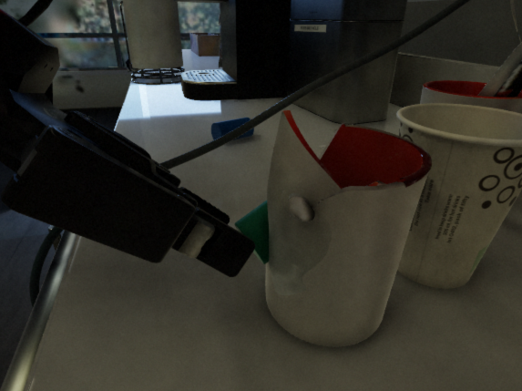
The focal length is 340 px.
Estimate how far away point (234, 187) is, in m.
0.384
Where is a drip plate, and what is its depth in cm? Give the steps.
Pixel: (187, 77)
Edge pixels: (181, 78), (230, 76)
Size in pixels = sqrt((230 - 181)^2 + (78 - 76)^2) = 49 px
True size: about 12.0 cm
Depth = focal length * true size / size in pixels = 340 * 12.0 / 49 = 83.3 cm
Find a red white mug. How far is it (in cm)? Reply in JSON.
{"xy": [367, 227], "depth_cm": 15.4}
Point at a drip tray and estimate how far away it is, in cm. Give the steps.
Pixel: (215, 90)
Edge pixels: (181, 87), (236, 95)
Size in pixels = sqrt((236 - 181)^2 + (95 - 87)^2) = 56 px
True size: about 13.4 cm
Depth = focal length * true size / size in pixels = 340 * 13.4 / 56 = 81.4 cm
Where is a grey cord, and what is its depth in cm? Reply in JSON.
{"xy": [291, 98], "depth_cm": 34.4}
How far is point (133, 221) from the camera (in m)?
0.122
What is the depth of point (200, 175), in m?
0.412
